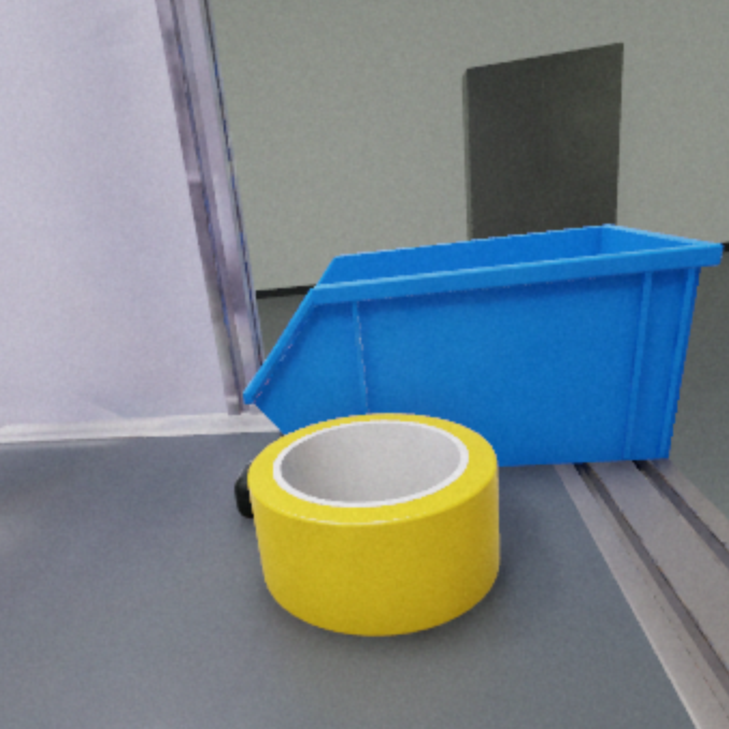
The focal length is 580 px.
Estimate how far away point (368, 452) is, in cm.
28.6
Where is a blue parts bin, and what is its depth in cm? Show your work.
Pixel: (575, 381)
Edge pixels: (266, 357), (688, 339)
Span in the image = √((688 - 266)² + (357 - 339)²) = 422 px
Physical span ≈ 21.0 cm
Depth = focal length × physical span / span in the image = 580 × 21.0 / 422 = 28.9 cm
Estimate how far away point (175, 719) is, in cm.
18.8
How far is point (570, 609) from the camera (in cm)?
21.3
